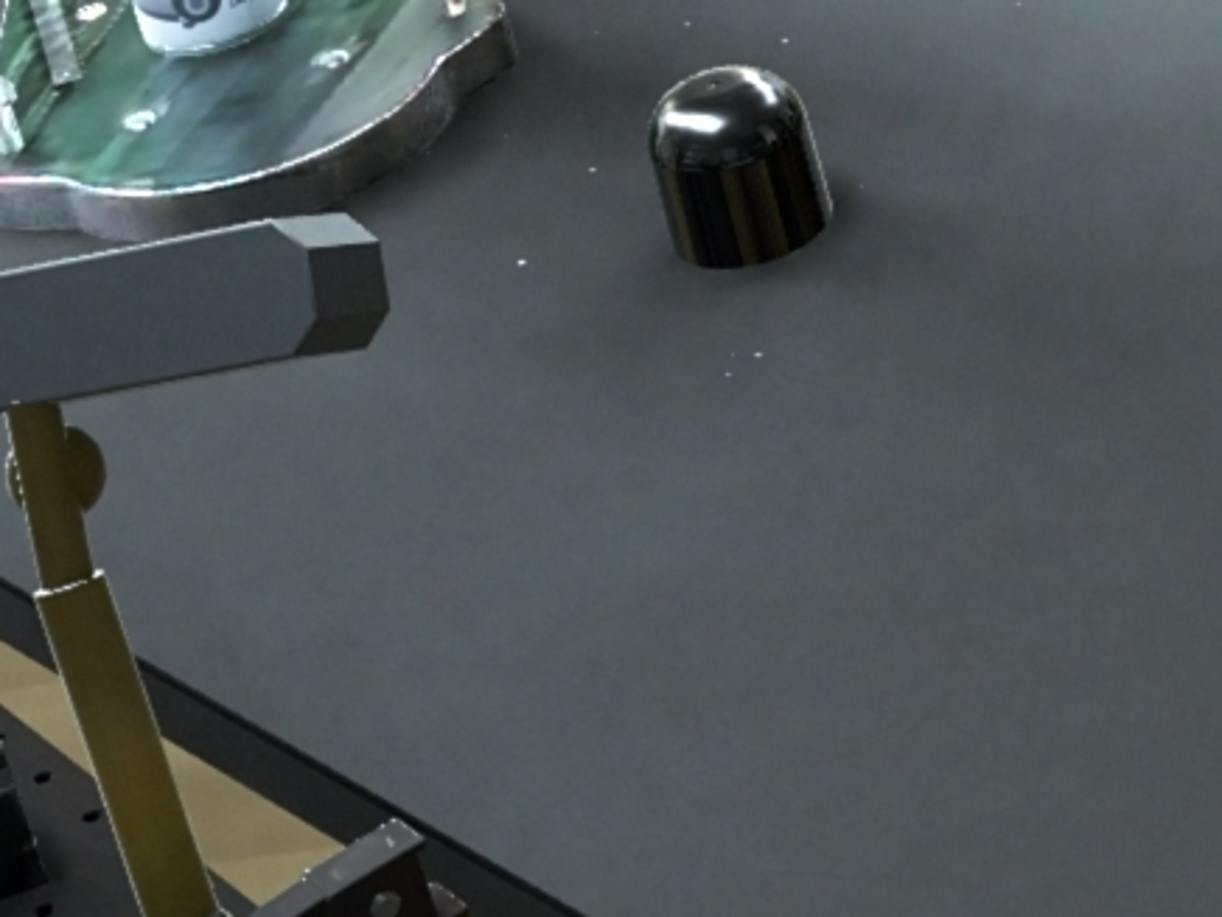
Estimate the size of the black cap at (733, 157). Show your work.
Actual span ≈ 6.3 cm
Opposite edges: (712, 70), (760, 263)
Apparent span = √((760 - 712)² + (263 - 70)²) = 199 px
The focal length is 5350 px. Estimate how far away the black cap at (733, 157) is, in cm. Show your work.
Distance = focal length · actual span / apparent span = 5350 · 6.3 / 199 = 169.4 cm
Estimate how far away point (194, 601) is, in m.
1.58
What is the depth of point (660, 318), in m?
1.67
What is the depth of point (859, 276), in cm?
166.9
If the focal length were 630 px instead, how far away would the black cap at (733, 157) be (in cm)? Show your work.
Distance = focal length · actual span / apparent span = 630 · 6.3 / 199 = 19.9 cm
